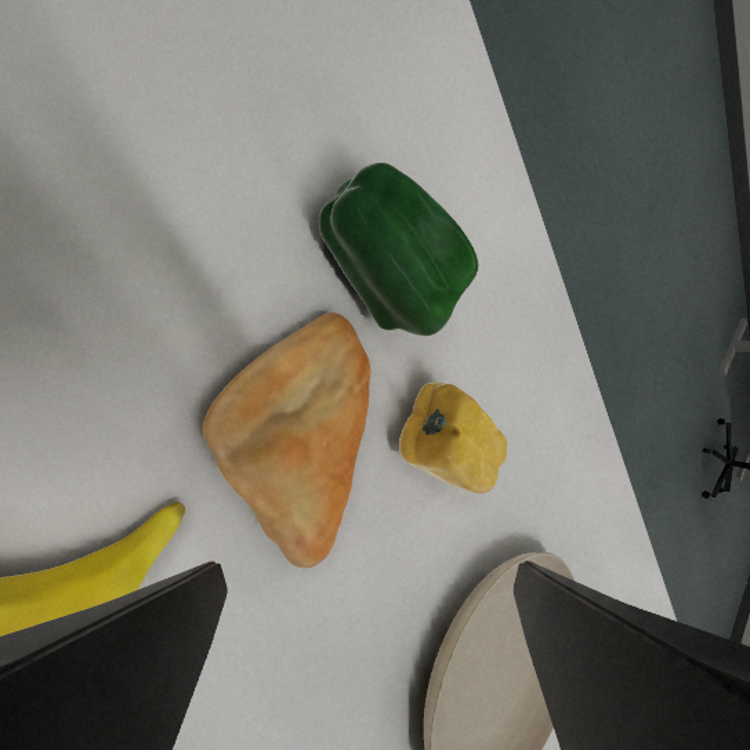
Prompt: Please check if the yellow pepper located at (468, 448)'s width goes beyond 0.027 m. (Y/N)
Response: Y

Prompt: Does the green pepper located at (377, 254) stretch wider than 0.03 m? (Y/N)
Response: Y

Prompt: Which object, the green pepper located at (377, 254) or the yellow pepper located at (468, 448), has more distance to the camera? Use a full sentence.
Response: Out of the green pepper located at (377, 254) and the yellow pepper located at (468, 448), the one further from the camera is the yellow pepper.

